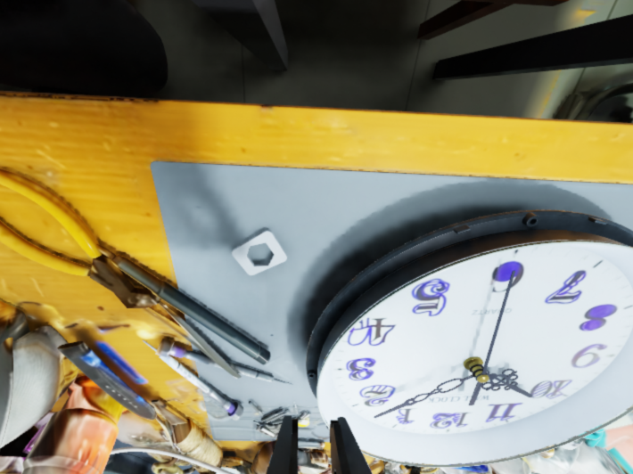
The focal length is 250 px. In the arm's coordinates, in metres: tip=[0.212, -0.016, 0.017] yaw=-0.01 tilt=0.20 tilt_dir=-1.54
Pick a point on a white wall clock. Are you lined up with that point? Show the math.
White wall clock: pixel (406, 359)
Spot straight below the gripper: (306, 276)
Error right in the picture ≈ 0.058 m
Error up in the picture ≈ -0.029 m
Picture right, in the arm's axes = (cos(yaw), sin(yaw)) = (cos(-0.01), sin(-0.01)) = (1.000, -0.010)
Picture up, in the arm's axes = (-sin(yaw), cos(yaw)) = (0.010, 1.000)
Move = error right * picture right + error up * picture up = 0.058 * (1.000, -0.010) + (-0.029) * (0.010, 1.000) = (0.058, -0.030) m
New position = tip + move = (0.212, -0.016) + (0.058, -0.030) = (0.270, -0.046) m
Length of the move = sqrt(0.058^2 + (-0.030)^2) = 0.065 m
Lined up (within 0.02 m)? 0.065 >= 0.02, so no
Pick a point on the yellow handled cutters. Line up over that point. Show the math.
Yellow handled cutters: pixel (113, 282)
Spot straight below the gripper: (306, 276)
Error right in the picture ≈ -0.129 m
Error up in the picture ≈ 0.001 m
Picture right, in the arm's axes = (cos(yaw), sin(yaw)) = (cos(-0.01), sin(-0.01)) = (1.000, -0.010)
Picture up, in the arm's axes = (-sin(yaw), cos(yaw)) = (0.010, 1.000)
Move = error right * picture right + error up * picture up = -0.129 * (1.000, -0.010) + 0.001 * (0.010, 1.000) = (-0.129, 0.002) m
New position = tip + move = (0.212, -0.016) + (-0.129, 0.002) = (0.083, -0.014) m
Length of the move = sqrt((-0.129)^2 + 0.002^2) = 0.129 m
Lined up already (within 0.02 m)? 0.129 >= 0.02, so no
